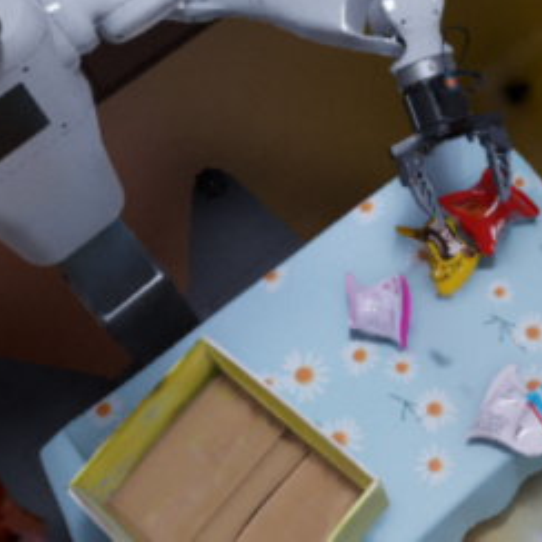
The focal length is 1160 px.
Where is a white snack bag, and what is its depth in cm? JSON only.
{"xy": [500, 407], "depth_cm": 148.5}
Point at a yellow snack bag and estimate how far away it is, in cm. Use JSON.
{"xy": [445, 245], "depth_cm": 160.9}
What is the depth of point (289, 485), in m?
1.50
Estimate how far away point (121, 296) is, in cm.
164.7
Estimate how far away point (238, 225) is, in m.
2.35
